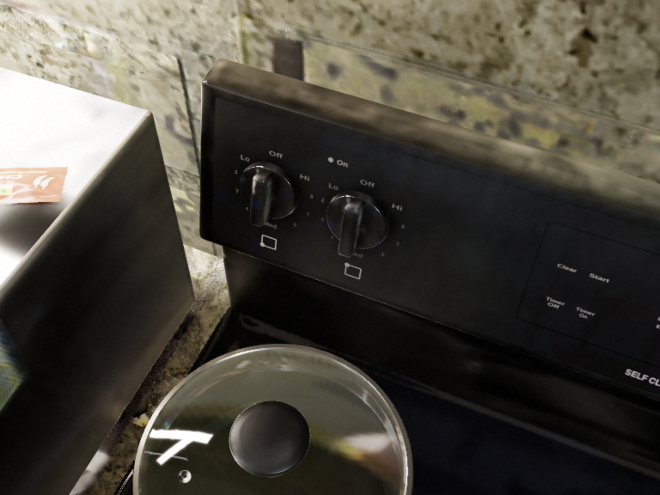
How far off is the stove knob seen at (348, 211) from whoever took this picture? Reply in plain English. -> Close to 0.551 meters.
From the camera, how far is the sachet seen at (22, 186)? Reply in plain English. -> Around 0.570 meters.
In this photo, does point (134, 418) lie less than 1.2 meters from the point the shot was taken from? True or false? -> true
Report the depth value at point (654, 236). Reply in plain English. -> 0.496 meters, roughly.
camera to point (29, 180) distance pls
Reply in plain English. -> It's roughly 0.573 meters from the lens.
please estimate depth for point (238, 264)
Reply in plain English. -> It's 0.714 meters away.
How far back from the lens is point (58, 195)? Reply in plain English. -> It's roughly 0.569 meters from the lens.
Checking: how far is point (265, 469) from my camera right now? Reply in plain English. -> I'd estimate 0.518 meters.
